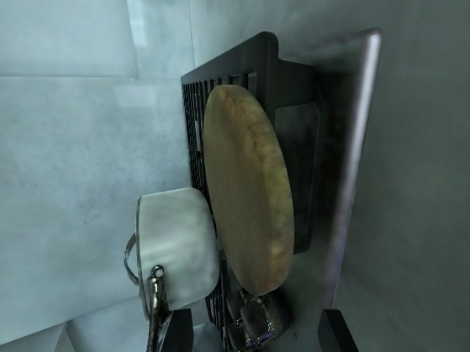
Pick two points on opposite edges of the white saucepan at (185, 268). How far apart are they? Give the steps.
Physical size ≈ 11.2 cm
Endpoints: (141, 272), (219, 266)
Size in the image = √((219 − 141)² + (272 − 266)²) = 78 px
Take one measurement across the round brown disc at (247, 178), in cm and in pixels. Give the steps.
Physical size ≈ 13.4 cm
Endpoints: (230, 85), (268, 292)
Size in the image = √((268 − 230)² + (292 − 85)²) = 210 px
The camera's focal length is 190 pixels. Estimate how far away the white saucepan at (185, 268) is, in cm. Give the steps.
Depth = focal length × physical size ÷ size in the image = 190 × 11.2 ÷ 78 = 27.3 cm
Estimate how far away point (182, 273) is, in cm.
27.7
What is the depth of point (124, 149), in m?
0.566
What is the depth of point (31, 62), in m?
0.461
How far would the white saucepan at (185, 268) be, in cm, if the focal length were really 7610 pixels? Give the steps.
Depth = focal length × physical size ÷ size in the image = 7610 × 11.2 ÷ 78 = 1092.7 cm
